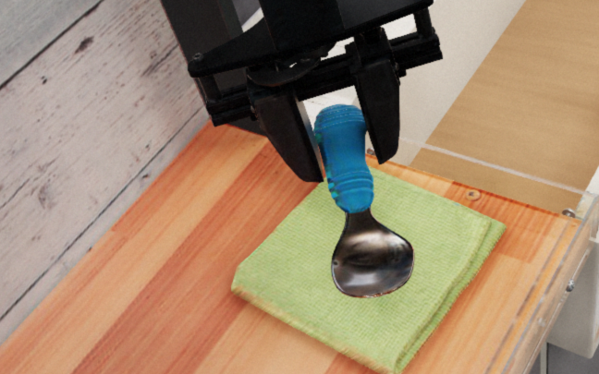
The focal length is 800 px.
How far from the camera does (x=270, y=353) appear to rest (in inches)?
15.66

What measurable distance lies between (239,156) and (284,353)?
14.8 cm

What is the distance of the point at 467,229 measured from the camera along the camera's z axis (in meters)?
0.41

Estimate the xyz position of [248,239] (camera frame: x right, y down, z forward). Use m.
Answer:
(-0.029, 0.030, 0.452)

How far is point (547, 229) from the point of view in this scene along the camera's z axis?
410mm

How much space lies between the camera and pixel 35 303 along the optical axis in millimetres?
452

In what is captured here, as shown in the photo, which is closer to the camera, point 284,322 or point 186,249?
point 284,322

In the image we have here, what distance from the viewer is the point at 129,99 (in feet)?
1.52

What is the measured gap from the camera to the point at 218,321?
0.42 metres

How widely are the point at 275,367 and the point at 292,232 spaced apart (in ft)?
0.26

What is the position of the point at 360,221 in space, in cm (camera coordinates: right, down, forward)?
(2.5, 1.4, 32.5)

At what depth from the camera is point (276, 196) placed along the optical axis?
46.9 centimetres

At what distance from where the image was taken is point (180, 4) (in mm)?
453

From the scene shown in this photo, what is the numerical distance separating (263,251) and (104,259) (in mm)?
99

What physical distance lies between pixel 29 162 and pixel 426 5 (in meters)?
0.23

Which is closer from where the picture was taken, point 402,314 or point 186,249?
point 402,314

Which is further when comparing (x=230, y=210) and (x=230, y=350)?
(x=230, y=210)
